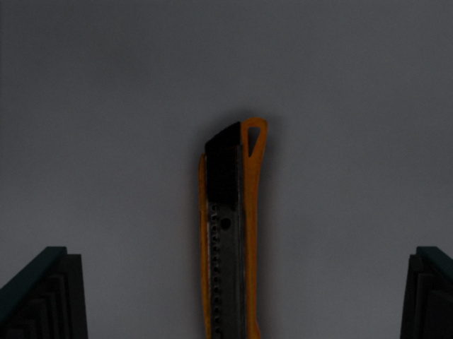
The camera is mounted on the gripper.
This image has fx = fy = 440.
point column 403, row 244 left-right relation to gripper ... Right.
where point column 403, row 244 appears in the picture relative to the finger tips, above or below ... Above.
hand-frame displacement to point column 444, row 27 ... Right 111 mm, up 65 mm, forward 159 mm.
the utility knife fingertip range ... 137 mm.
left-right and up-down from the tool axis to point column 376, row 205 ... Right 77 mm, down 27 mm.
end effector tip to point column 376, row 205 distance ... 162 mm.
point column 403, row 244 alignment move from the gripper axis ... Right 91 mm, down 47 mm.
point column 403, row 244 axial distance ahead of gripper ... 133 mm.
